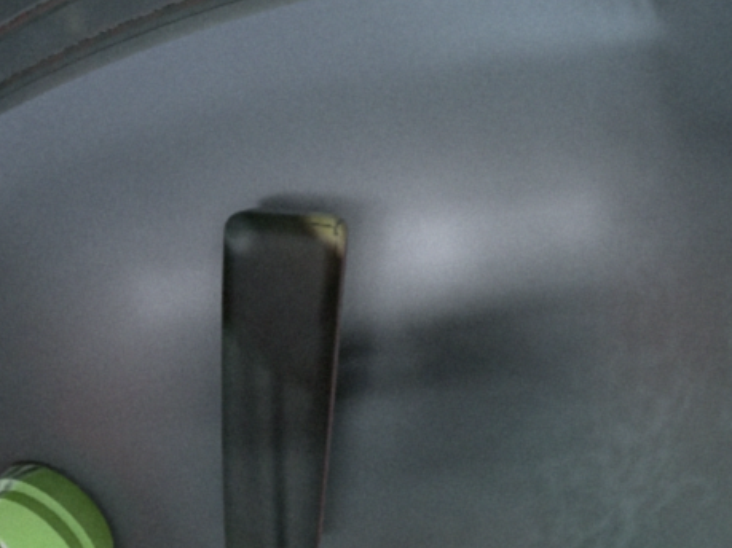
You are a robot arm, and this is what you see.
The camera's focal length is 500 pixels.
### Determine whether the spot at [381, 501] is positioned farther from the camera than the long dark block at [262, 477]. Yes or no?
yes

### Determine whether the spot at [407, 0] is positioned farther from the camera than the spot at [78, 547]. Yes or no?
no

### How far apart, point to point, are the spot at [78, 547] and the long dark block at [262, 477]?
about 12.6 cm

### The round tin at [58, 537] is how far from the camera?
about 19.6 cm

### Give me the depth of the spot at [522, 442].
about 20.5 cm

